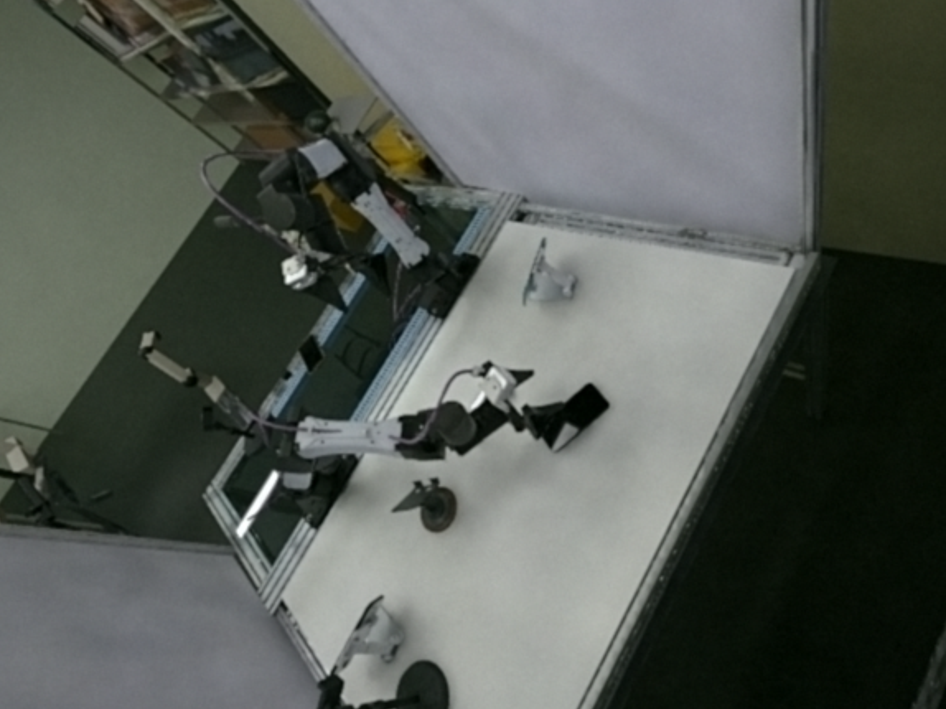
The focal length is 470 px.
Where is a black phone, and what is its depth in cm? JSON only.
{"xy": [564, 429], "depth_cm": 91.9}
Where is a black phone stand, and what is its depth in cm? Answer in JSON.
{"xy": [414, 701], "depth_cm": 81.8}
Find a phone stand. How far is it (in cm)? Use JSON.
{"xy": [384, 645], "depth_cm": 88.8}
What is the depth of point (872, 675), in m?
1.223
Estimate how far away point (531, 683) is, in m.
0.768
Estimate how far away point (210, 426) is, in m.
1.240
